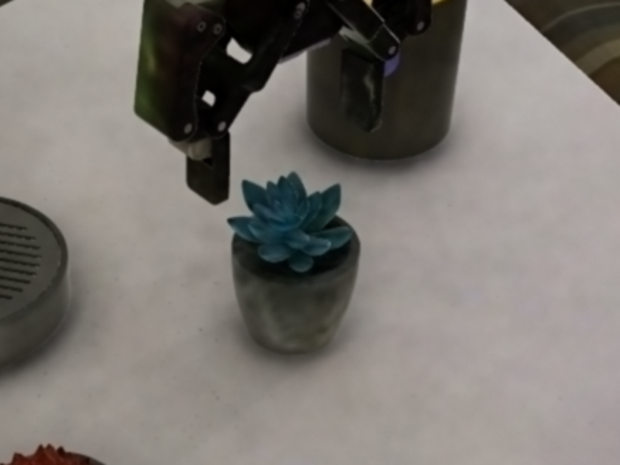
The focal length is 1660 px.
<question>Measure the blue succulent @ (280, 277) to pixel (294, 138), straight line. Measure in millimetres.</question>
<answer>194 millimeters</answer>
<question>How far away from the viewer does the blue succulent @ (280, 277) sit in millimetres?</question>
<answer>772 millimeters</answer>
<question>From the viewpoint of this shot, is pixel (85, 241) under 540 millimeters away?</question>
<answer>nope</answer>
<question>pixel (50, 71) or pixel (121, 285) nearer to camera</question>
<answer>pixel (121, 285)</answer>
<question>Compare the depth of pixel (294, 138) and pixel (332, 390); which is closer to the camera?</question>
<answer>pixel (332, 390)</answer>
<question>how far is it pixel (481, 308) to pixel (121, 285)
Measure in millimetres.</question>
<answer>182 millimeters</answer>
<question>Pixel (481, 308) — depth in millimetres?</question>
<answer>839 millimeters</answer>
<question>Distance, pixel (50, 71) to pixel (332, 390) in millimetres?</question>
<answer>317 millimeters</answer>
